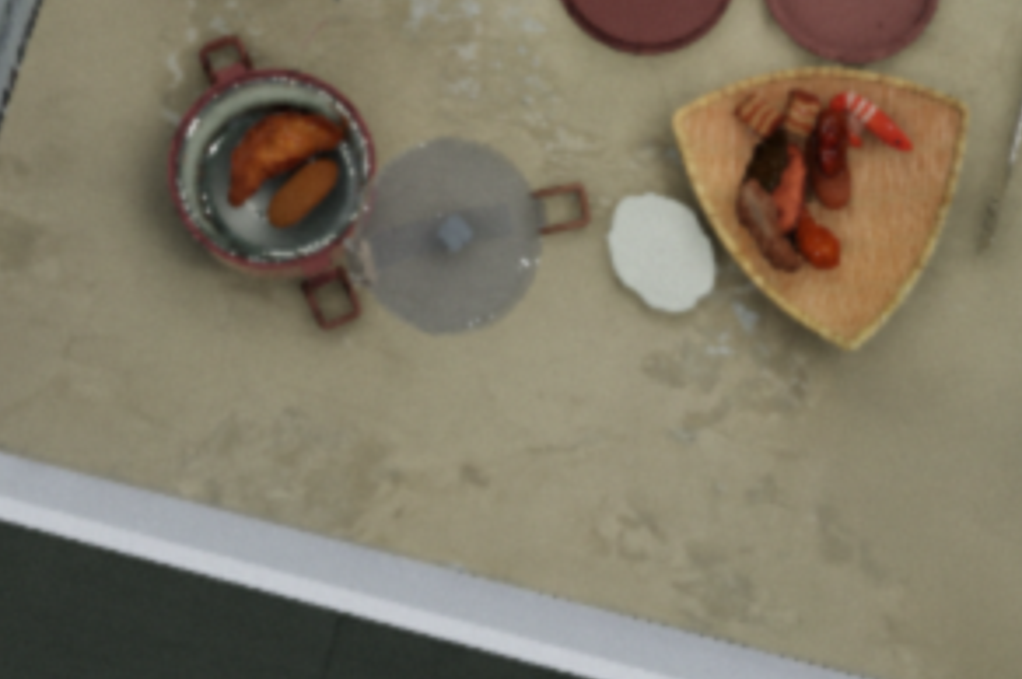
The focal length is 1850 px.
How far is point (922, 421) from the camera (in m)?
1.400
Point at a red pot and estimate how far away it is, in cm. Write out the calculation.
Position in the image: (201, 131)
Edges: (235, 268), (331, 84)
Apparent span = sqrt((331 - 235)^2 + (268 - 84)^2) = 208 px
Real span: about 14.9 cm
Depth = focal length * real span / apparent span = 1850 * 14.9 / 208 = 132.5 cm
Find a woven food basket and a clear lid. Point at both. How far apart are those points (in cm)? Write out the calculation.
Woven food basket: at (883, 250), depth: about 140.1 cm
Clear lid: at (470, 264), depth: about 135.7 cm
Difference across the image: about 30.8 cm
Depth difference = 140.1 - 135.7 = 4.4 cm
Total distance = sqrt(difference across the image^2 + depth difference^2) = sqrt(30.8^2 + 4.4^2) = 31.1 cm
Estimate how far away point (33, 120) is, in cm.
135.7
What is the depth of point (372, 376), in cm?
135.5
